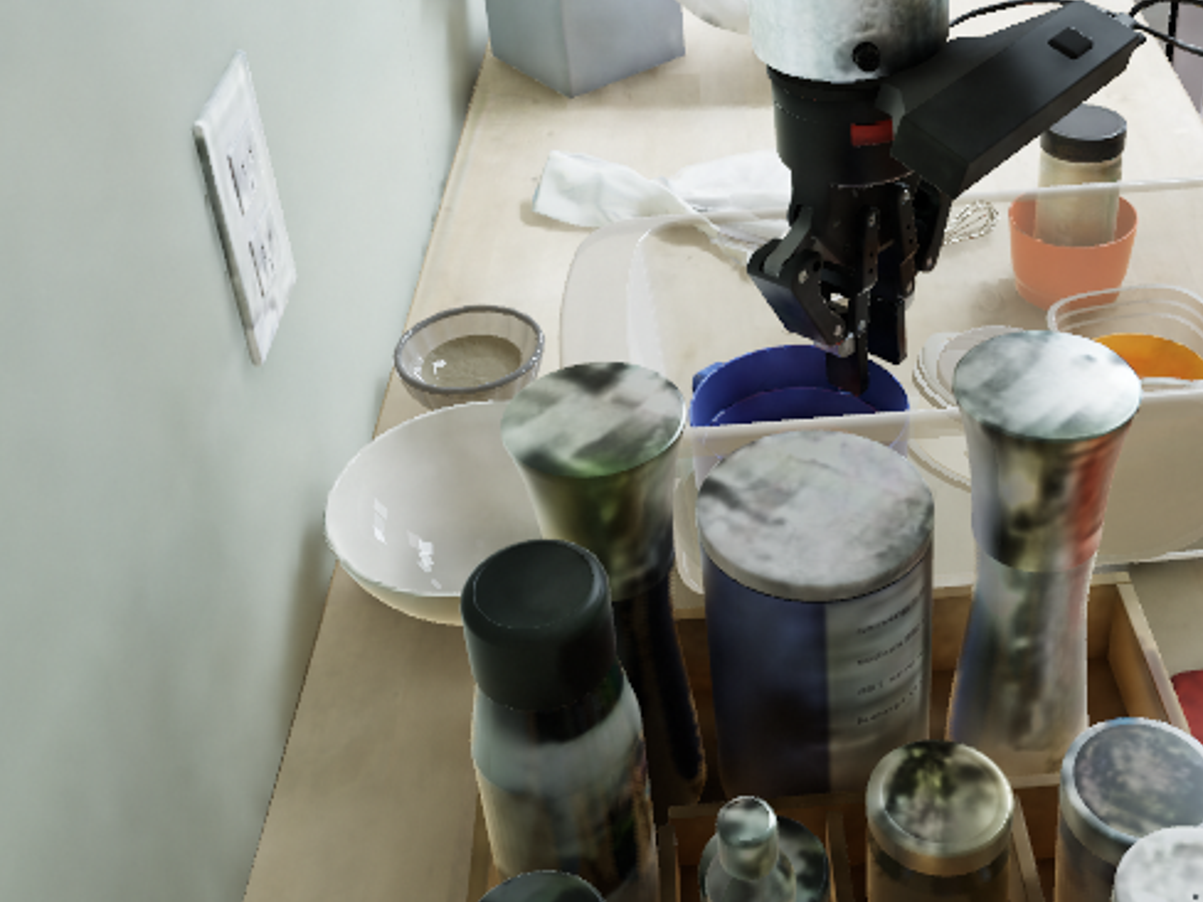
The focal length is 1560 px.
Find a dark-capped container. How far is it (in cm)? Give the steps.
Pixel: (541, 600)
Edge pixels: (473, 763), (642, 744)
Apparent size = sqrt((642 - 473)**2 + (763 - 744)**2) = 170 px
Physical size ~ 5.5 cm
Depth = focal length * physical size / apparent size = 1560 * 5.5 / 170 = 50.5 cm
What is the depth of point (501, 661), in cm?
46.8
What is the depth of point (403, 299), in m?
0.953
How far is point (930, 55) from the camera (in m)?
0.666
